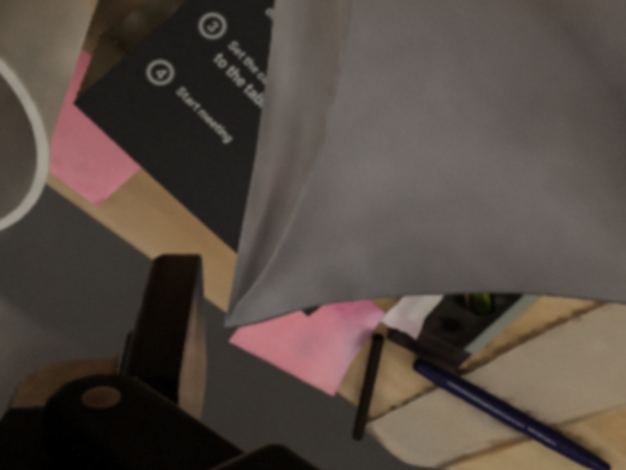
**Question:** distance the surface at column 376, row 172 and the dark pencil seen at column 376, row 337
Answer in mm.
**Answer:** About 404 mm

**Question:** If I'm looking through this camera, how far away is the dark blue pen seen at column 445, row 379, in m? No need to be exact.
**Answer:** About 0.60 m

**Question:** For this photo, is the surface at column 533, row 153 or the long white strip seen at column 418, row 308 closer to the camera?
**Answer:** The surface at column 533, row 153

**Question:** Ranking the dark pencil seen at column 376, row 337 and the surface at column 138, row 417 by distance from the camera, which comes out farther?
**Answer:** The dark pencil seen at column 376, row 337

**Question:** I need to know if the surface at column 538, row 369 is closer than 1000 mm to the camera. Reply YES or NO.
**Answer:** YES

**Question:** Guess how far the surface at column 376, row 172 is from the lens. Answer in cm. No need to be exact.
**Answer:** About 20 cm

